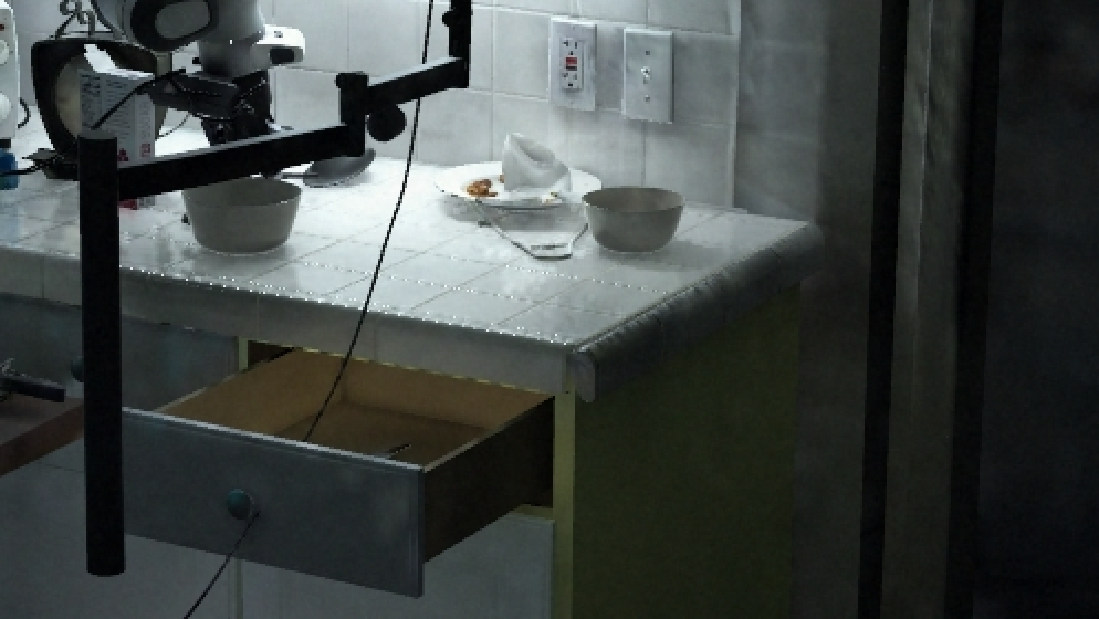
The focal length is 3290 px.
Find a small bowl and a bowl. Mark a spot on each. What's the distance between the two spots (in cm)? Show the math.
Small bowl: pixel (620, 231), depth: about 390.0 cm
Bowl: pixel (257, 211), depth: about 387.1 cm
Difference in the image plane: about 42.9 cm
Depth difference = 390.0 - 387.1 = 2.9 cm
Straight-line distance = sqrt(difference in the image plane^2 + depth difference^2) = sqrt(42.9^2 + 2.9^2) = 43.0 cm
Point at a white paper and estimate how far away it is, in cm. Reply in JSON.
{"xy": [534, 171], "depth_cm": 405.9}
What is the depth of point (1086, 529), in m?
5.38
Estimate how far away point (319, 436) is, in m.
3.81
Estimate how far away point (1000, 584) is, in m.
5.44
